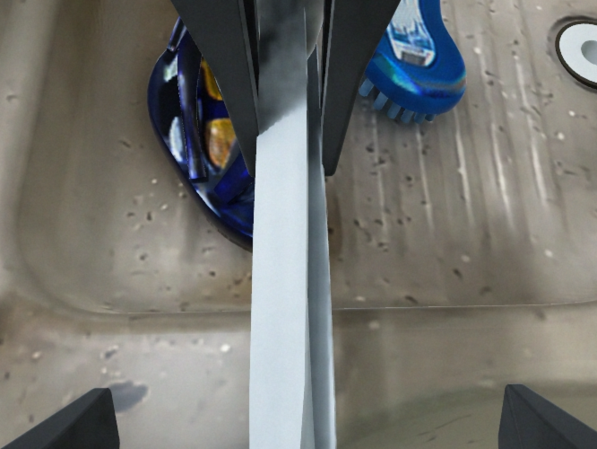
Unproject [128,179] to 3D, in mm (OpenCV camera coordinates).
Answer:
(-83, -22, 311)

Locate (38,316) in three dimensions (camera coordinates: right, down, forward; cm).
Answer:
(-9.4, 3.3, 22.9)

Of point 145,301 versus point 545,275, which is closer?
point 145,301

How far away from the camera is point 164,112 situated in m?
0.313

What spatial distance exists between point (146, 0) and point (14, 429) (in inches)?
9.66

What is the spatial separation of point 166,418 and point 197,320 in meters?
0.035

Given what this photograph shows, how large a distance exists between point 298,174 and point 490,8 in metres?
0.337

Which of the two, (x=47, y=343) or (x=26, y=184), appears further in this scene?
(x=26, y=184)

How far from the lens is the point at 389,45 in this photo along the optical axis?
0.327 meters

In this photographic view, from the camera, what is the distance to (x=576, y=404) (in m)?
0.228

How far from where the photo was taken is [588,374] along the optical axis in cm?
21.6

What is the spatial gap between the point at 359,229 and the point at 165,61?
0.132m

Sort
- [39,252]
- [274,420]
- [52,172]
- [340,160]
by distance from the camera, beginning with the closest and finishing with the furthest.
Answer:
[274,420] < [39,252] < [52,172] < [340,160]

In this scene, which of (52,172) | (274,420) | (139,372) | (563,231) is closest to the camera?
(274,420)

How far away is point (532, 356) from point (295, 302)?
12.5 cm

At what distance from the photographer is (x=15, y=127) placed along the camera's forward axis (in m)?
0.266

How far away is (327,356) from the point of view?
143 millimetres

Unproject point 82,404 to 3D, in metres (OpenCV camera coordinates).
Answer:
(-0.034, 0.029, 0.102)

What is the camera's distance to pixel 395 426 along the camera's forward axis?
0.216 metres

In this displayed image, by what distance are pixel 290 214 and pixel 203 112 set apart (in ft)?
0.623

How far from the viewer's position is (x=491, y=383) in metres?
0.216

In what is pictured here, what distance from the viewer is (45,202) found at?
27.4cm
